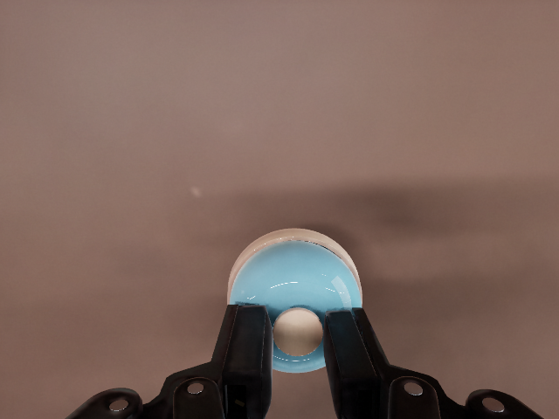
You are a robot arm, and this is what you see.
Prompt: How far into the scene is the spot at (462, 180), counting from the camera? A rough figure will do. Write numbers in words.
Response: nine inches

Prompt: I want to know how far the spot at (27, 114) is from the camera. A rough figure will do. Write numbers in words.
Response: nine inches

Prompt: What's the depth of the spot at (119, 237) in this frame? A rough figure will do. Write numbers in words.
Response: nine inches

Prompt: the depth at the spot at (341, 51)? A rough figure will do. Write numbers in words.
Response: eight inches

Prompt: Find the distance between the spot at (440, 35) and the camera. A rough figure will do. Write numbers in words.
Response: eight inches

Prompt: Can you estimate how far the spot at (462, 180) is from the spot at (440, 35)? A rough figure will do. Write numbers in words.
Response: three inches

